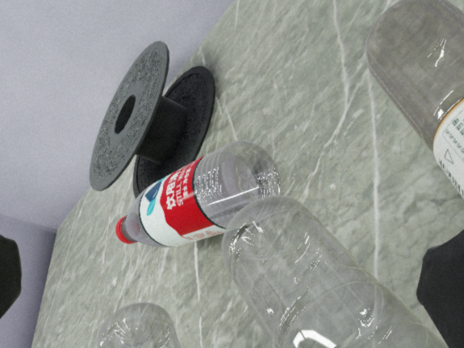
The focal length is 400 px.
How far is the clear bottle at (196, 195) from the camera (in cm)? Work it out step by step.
Actual size ≈ 6.0 cm
Endpoints: (181, 168), (217, 233)
Size in the image = √((217 - 181)² + (233 - 168)²) = 74 px
Distance = focal length · actual size / size in the image = 400 · 6.0 / 74 = 32.4 cm
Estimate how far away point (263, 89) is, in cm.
38.8
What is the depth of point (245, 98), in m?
0.41
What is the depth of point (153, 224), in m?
0.34
